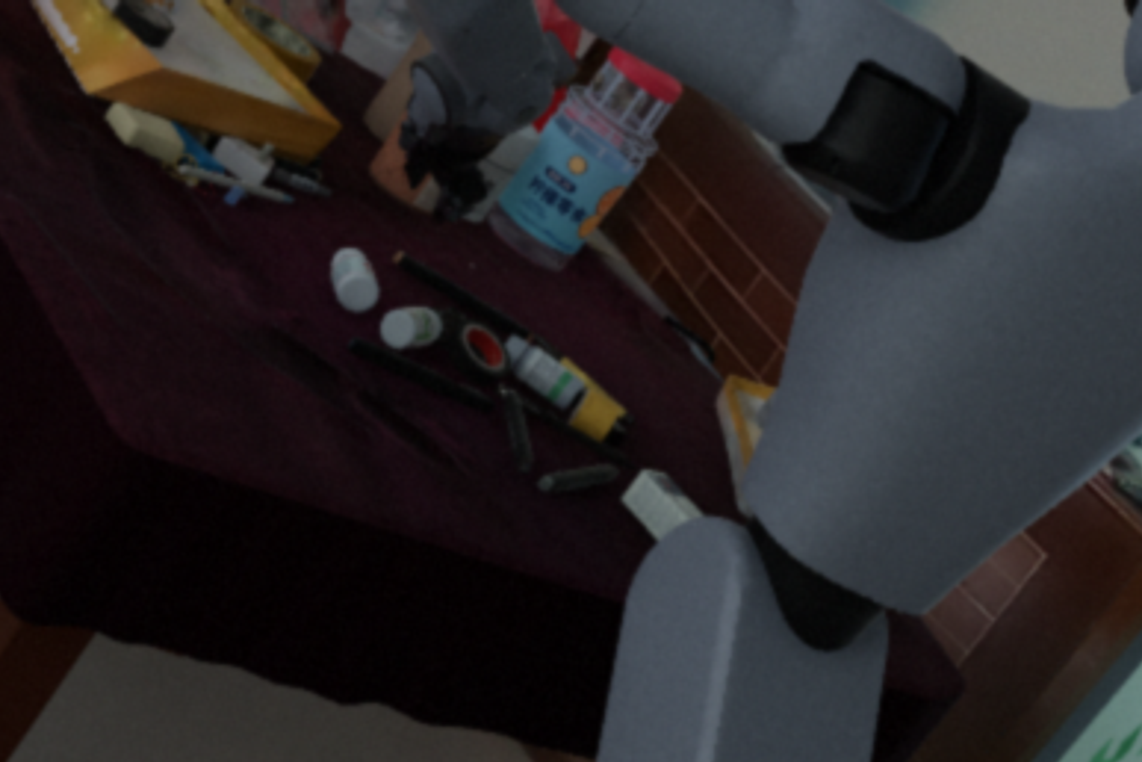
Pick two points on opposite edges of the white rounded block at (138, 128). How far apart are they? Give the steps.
Actual size ≈ 7.0 cm
Edge pixels: (106, 112), (182, 150)
Size in pixels = √((182 - 106)² + (150 - 112)²) = 85 px
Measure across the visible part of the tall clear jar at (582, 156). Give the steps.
Actual size ≈ 10.3 cm
Edge pixels: (543, 130), (626, 185)
Size in pixels = √((626 - 543)² + (185 - 130)²) = 100 px
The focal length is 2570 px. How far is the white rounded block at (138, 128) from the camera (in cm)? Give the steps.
Distance from the camera = focal length · actual size / size in pixels = 2570 · 7.0 / 85 = 211.6 cm
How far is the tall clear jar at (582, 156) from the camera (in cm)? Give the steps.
Distance from the camera = focal length · actual size / size in pixels = 2570 · 10.3 / 100 = 264.7 cm
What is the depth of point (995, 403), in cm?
183.6
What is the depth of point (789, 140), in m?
1.724
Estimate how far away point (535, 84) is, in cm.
195.0
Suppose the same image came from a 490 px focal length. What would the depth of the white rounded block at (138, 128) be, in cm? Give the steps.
Distance from the camera = focal length · actual size / size in pixels = 490 · 7.0 / 85 = 40.4 cm
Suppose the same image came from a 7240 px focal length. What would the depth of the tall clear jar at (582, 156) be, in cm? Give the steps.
Distance from the camera = focal length · actual size / size in pixels = 7240 · 10.3 / 100 = 745.7 cm
